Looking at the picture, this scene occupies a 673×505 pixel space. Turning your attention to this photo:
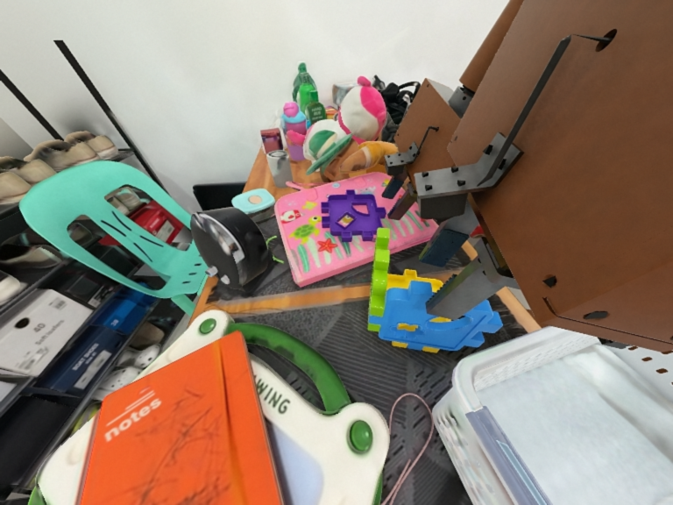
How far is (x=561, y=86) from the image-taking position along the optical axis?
3.15 inches

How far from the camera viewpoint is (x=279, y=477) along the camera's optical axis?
17.1 centimetres

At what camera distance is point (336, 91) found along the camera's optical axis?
2.527 feet

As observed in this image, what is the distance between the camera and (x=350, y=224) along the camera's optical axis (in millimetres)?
382

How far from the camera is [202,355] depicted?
9.07 inches

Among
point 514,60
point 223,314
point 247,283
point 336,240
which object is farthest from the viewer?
point 336,240

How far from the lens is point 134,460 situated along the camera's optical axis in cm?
17.3

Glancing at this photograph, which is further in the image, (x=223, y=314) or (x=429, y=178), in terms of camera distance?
(x=223, y=314)

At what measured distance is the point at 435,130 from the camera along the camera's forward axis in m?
0.261

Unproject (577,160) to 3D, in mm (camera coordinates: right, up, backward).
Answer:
(79, 30, -67)

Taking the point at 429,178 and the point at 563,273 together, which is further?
the point at 429,178

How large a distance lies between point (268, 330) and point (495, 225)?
0.260m

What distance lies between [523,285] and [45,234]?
936mm

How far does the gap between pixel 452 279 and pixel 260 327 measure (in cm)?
23.5

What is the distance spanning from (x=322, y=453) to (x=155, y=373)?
19.1cm

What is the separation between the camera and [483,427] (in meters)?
0.117

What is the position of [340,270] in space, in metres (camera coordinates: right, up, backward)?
(0.007, -0.030, -0.351)
